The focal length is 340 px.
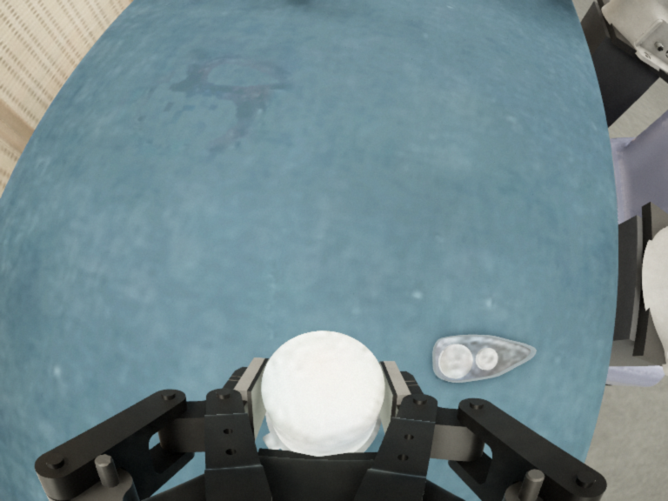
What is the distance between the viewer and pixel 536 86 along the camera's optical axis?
312mm

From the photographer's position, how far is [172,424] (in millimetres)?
91

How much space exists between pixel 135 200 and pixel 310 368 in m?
0.244

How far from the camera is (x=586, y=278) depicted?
0.825ft

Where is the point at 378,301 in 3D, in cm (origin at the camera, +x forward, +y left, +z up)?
(24.9, -3.3, -3.8)

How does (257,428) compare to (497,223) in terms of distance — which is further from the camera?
(497,223)

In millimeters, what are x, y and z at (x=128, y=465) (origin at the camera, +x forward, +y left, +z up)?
(67, 55, -58)

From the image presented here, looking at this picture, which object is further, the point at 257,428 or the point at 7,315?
the point at 7,315

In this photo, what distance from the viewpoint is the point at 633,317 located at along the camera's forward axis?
24.2cm

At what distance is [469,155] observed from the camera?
0.283 m

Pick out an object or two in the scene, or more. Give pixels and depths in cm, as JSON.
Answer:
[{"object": "clear correction tape", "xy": [459, 356], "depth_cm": 22.3}, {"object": "white tapered cylinder", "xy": [323, 393], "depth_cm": 12.0}]

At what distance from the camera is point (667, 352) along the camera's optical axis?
21.2 cm

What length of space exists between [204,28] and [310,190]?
0.274 meters

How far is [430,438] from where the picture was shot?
72mm

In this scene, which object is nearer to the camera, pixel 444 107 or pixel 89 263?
pixel 89 263

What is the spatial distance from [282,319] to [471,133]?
9.33 inches

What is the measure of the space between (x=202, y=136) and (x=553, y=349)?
1.197 ft

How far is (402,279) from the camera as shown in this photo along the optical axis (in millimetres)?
253
